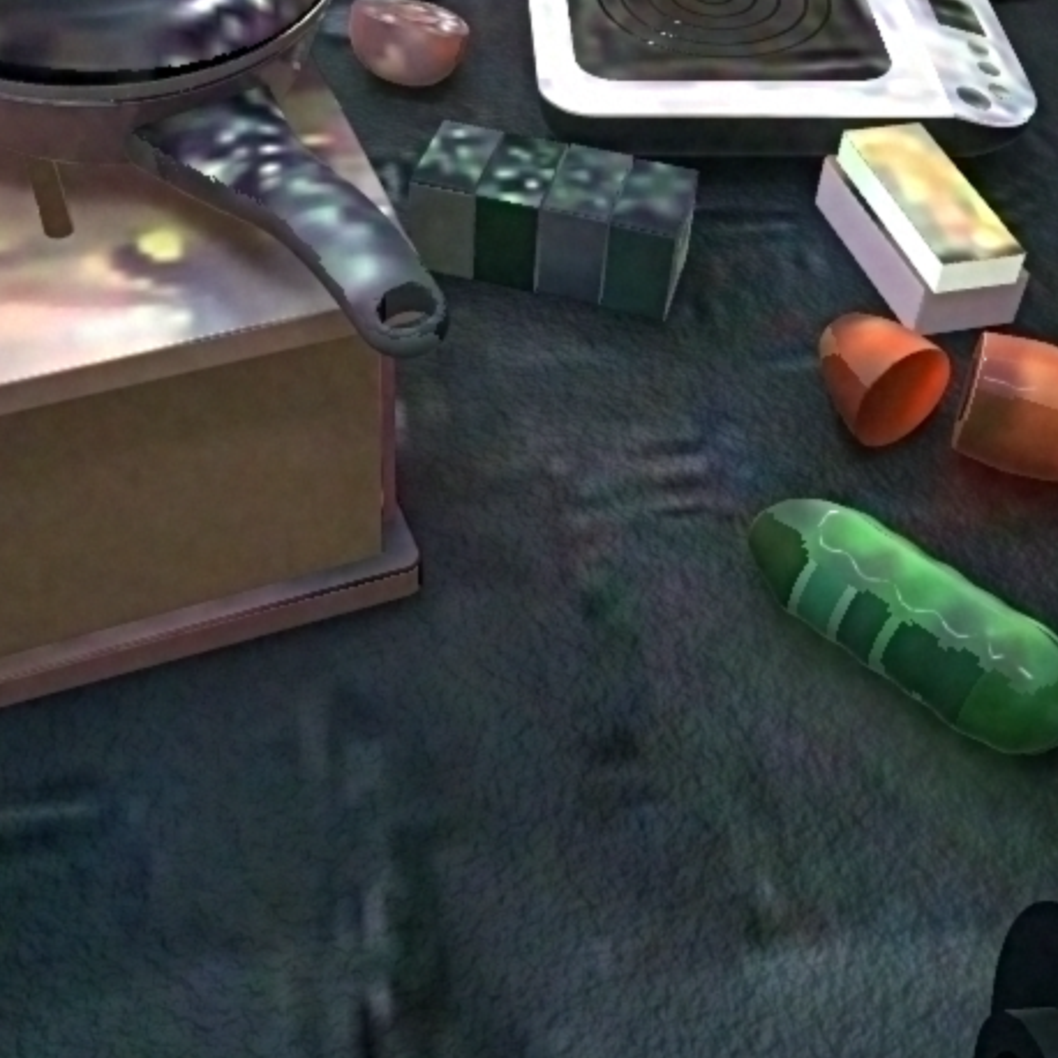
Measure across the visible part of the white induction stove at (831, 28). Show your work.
Real span ≈ 18.3 cm
Edges: (529, 28), (1002, 28)
Span in pixels = 1002 - 529 = 473 px
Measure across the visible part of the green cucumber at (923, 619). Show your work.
Real span ≈ 3.2 cm
Edges: (887, 678), (954, 570)
Span in pixels = √((954 - 887)² + (678 - 570)²) = 127 px
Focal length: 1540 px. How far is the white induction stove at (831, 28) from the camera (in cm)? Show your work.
Distance = focal length × real span / span in pixels = 1540 × 18.3 / 473 = 59.6 cm
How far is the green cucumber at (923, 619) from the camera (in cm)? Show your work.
Distance = focal length × real span / span in pixels = 1540 × 3.2 / 127 = 38.8 cm
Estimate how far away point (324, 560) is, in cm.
40.6
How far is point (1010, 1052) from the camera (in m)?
0.202
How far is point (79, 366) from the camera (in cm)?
32.2
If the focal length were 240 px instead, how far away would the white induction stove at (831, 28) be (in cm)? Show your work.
Distance = focal length × real span / span in pixels = 240 × 18.3 / 473 = 9.3 cm
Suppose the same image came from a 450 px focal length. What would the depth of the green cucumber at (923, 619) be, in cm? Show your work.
Distance = focal length × real span / span in pixels = 450 × 3.2 / 127 = 11.3 cm
